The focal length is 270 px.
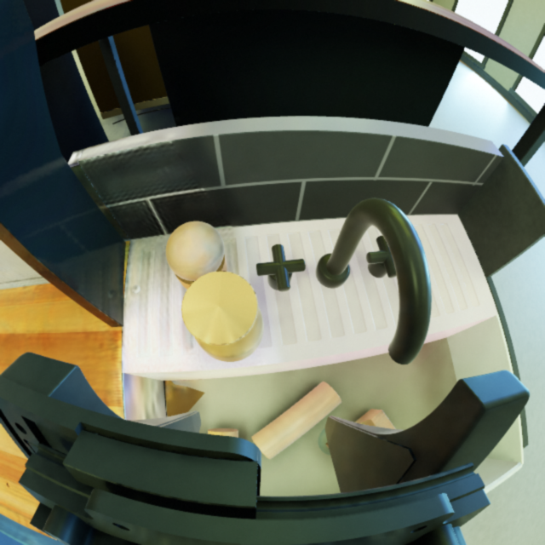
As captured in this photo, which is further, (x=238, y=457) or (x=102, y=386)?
(x=102, y=386)

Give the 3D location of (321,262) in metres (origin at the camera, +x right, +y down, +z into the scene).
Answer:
(0.037, -0.007, 0.203)

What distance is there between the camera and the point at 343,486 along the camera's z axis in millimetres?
100

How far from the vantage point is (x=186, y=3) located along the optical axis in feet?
0.49

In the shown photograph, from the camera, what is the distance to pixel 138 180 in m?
0.16

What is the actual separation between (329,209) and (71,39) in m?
0.30

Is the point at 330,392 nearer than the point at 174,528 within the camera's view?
No

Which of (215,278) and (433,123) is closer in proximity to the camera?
(215,278)

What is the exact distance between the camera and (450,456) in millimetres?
44

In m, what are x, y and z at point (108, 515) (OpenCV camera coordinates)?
(-0.020, 0.029, 0.019)

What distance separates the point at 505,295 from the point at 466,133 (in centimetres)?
114.9

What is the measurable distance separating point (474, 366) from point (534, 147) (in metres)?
0.58

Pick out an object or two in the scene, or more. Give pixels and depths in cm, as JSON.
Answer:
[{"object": "long pale wooden cylinder", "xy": [291, 426], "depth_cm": 21.8}, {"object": "egg", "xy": [193, 255], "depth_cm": 16.6}]

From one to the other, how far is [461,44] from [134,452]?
44.5 centimetres

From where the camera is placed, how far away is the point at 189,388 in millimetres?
254

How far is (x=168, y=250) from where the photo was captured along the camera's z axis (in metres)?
0.17

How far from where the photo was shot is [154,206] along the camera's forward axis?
0.619ft

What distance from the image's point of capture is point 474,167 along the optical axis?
0.18m
